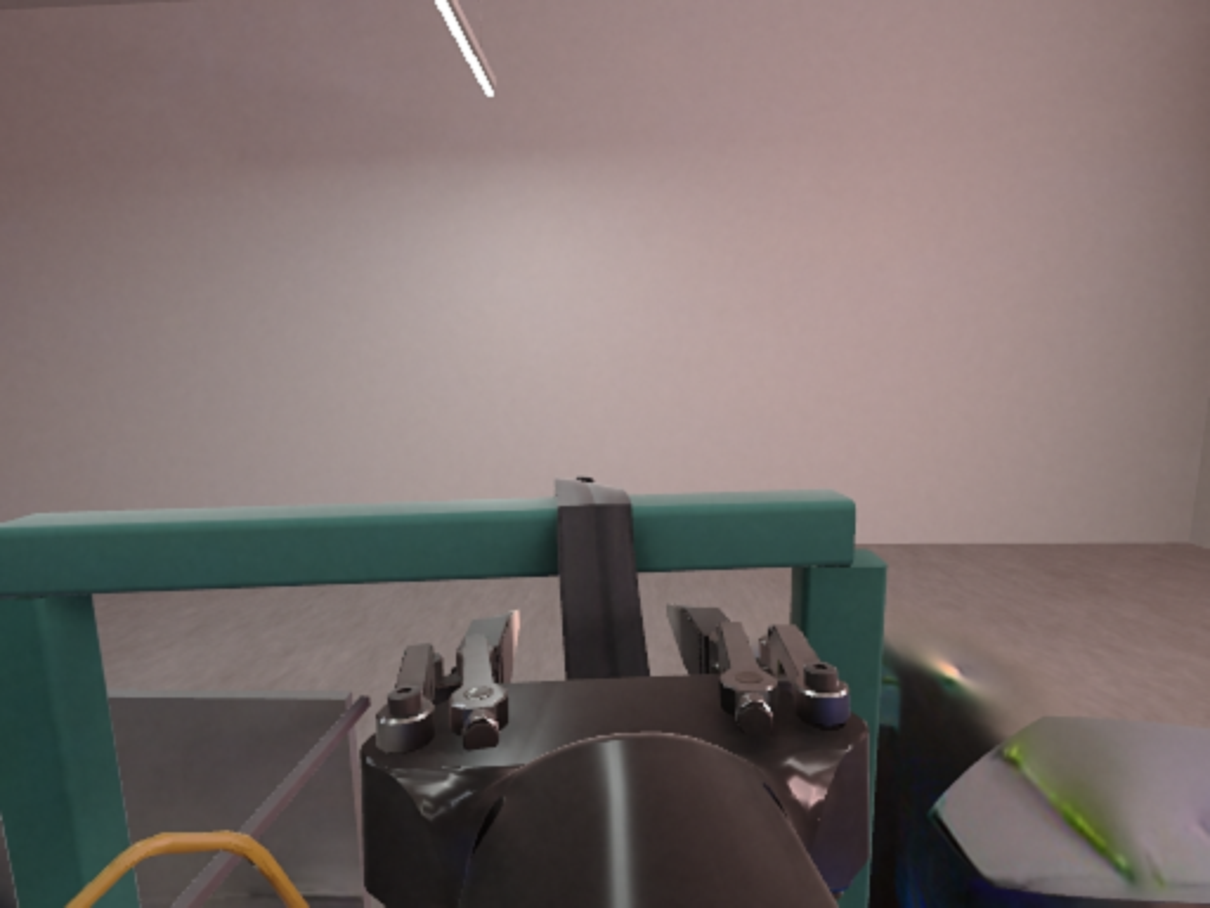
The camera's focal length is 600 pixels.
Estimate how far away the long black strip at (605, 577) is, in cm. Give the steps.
Physical size: about 3.1 cm
Opposite edges: (560, 580), (638, 575)
Size in pixels = sqrt((638 - 560)^2 + (580 - 575)^2) = 78 px
Depth = focal length * physical size / size in pixels = 600 * 3.1 / 78 = 23.8 cm
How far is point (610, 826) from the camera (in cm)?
6.5
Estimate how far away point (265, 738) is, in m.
0.651
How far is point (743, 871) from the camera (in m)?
0.059
